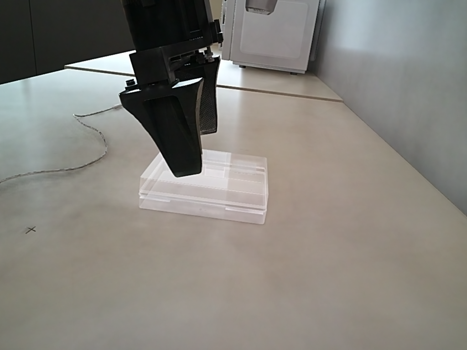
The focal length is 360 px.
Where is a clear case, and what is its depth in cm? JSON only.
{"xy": [210, 194], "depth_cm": 29.4}
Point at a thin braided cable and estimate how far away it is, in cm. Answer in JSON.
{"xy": [116, 106], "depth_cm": 59.2}
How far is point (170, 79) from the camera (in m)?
0.233
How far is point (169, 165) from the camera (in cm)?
27.1
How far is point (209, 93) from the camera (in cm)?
35.4
